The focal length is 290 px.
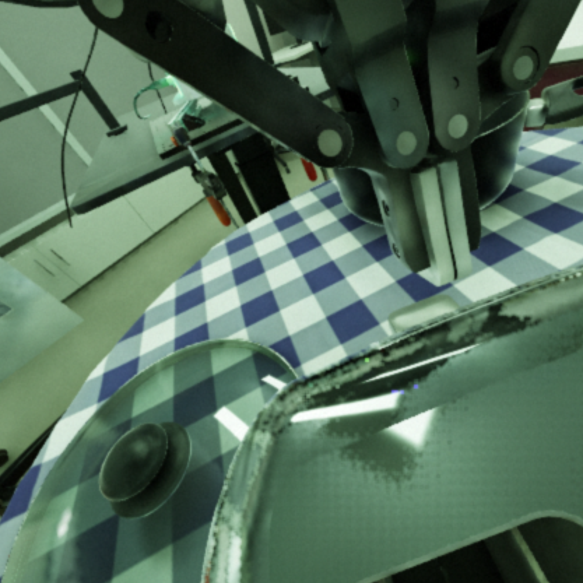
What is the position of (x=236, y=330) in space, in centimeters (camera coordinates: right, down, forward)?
(-5.6, 4.2, 35.0)

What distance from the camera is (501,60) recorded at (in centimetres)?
5.8

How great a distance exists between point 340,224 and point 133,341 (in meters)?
0.315

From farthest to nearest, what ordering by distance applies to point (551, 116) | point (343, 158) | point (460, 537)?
point (551, 116) > point (343, 158) > point (460, 537)

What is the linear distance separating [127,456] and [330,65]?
25.0cm

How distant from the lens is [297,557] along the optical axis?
43mm

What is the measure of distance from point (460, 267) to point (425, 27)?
0.193 ft

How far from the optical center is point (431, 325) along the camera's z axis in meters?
0.064

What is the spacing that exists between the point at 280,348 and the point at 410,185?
0.831 feet

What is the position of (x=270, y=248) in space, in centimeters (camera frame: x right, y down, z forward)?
(-2.4, -6.8, 44.3)

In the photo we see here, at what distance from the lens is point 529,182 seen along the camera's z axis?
337 millimetres

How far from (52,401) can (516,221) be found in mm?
1939

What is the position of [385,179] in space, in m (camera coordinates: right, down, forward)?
(0.026, -0.030, 0.074)

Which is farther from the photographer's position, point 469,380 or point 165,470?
point 165,470

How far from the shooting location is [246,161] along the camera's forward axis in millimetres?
618

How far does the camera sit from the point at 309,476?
4.9cm

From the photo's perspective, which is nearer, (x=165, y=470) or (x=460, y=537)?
(x=460, y=537)

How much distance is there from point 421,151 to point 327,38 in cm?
3.7

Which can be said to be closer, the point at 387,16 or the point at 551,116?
the point at 387,16

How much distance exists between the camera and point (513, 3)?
5.8 cm

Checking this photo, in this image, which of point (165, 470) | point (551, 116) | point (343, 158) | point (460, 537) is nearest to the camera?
point (460, 537)

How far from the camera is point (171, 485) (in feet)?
0.730

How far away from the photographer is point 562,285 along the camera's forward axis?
0.182 ft
